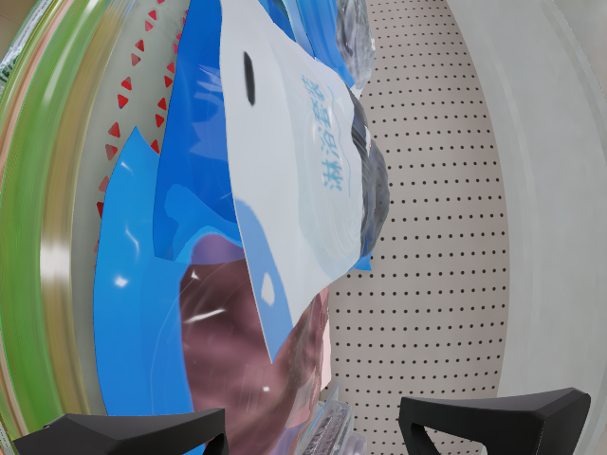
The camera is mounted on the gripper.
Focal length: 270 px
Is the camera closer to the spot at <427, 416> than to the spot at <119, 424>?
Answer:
No
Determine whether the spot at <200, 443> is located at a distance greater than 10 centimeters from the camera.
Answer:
No
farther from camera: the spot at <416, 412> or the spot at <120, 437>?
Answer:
spot at <416, 412>
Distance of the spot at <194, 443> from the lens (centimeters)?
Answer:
5.8
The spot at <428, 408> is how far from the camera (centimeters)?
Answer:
7.2
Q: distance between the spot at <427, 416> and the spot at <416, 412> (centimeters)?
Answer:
0.8
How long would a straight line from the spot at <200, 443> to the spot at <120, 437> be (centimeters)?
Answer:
3.9
